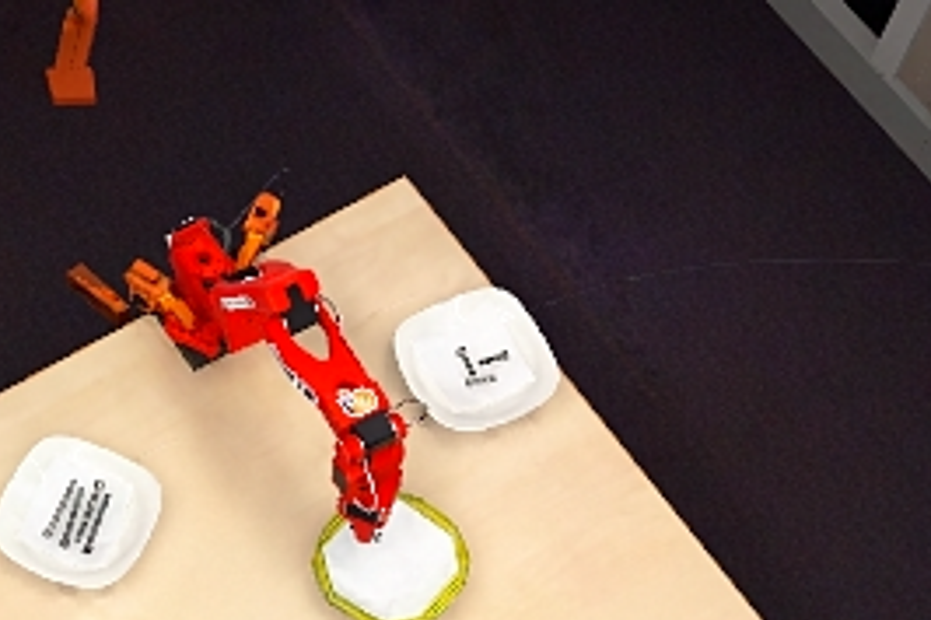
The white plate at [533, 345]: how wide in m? 0.15
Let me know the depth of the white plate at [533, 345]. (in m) 2.14
